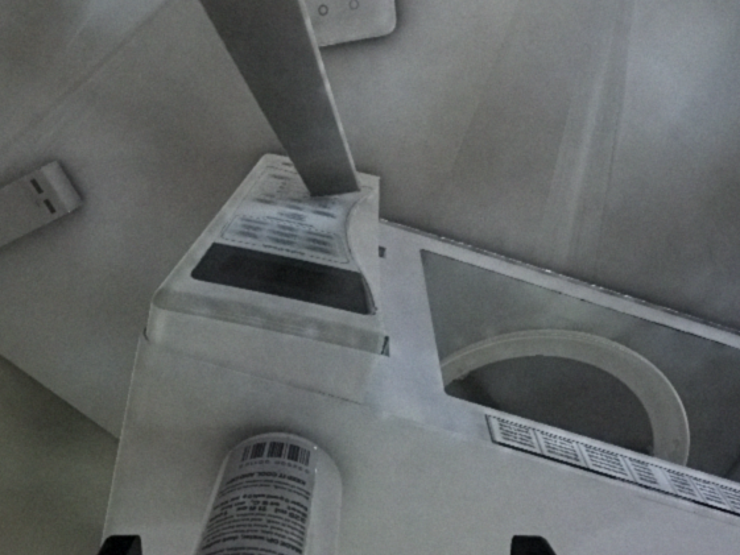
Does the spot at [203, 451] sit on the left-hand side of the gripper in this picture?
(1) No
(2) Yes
(2) Yes

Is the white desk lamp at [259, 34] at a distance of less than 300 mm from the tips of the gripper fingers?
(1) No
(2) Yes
(2) Yes

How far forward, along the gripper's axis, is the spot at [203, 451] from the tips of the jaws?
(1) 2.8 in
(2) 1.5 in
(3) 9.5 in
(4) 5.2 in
(4) 5.2 in

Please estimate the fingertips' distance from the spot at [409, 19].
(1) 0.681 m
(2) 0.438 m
(2) 0.438 m

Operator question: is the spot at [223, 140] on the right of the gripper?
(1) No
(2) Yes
(1) No

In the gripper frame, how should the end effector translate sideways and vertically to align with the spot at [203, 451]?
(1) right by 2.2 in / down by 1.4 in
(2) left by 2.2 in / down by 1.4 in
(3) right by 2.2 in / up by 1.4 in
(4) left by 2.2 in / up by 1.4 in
(2) left by 2.2 in / down by 1.4 in

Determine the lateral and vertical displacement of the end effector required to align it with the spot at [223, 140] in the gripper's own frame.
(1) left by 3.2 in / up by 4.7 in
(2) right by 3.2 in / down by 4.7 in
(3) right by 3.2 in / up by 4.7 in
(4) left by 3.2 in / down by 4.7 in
(1) left by 3.2 in / up by 4.7 in

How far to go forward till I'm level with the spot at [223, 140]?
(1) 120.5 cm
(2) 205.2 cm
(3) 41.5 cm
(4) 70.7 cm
(3) 41.5 cm

